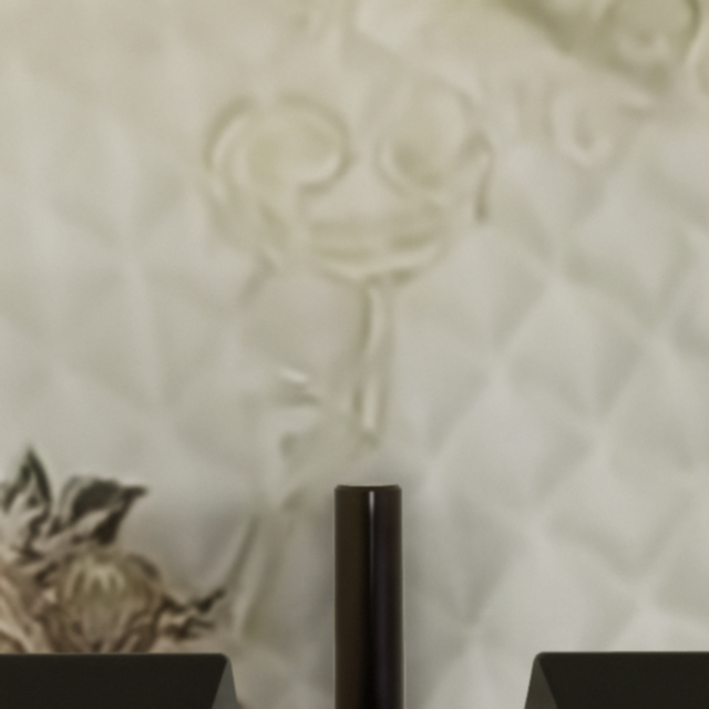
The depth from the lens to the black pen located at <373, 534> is 13.9cm.
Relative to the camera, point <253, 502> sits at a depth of 17.0cm.
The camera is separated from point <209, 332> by 17.5cm.
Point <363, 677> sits 13.6cm from the camera.
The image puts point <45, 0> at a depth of 18.8cm.
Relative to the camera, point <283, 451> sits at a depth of 17.1cm.
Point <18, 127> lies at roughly 18.3cm from the camera.
